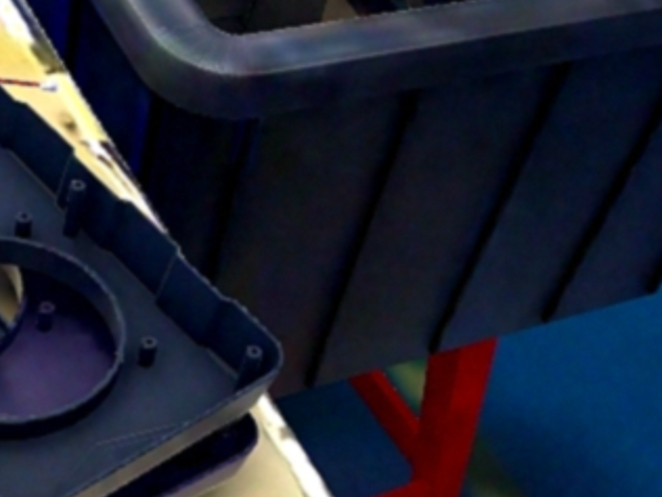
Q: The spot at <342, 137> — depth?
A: I'd say 102.5 cm.
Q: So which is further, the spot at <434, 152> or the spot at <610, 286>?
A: My answer is the spot at <610, 286>.
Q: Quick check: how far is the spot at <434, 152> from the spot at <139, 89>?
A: approx 20.6 cm
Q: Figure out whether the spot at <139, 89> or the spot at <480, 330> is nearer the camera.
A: The spot at <139, 89> is nearer.
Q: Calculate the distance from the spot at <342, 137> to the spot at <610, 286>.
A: The distance is about 43.0 cm.
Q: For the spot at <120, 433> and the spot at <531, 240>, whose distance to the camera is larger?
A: Farther: the spot at <531, 240>
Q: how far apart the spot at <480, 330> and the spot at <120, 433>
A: 67.8 cm
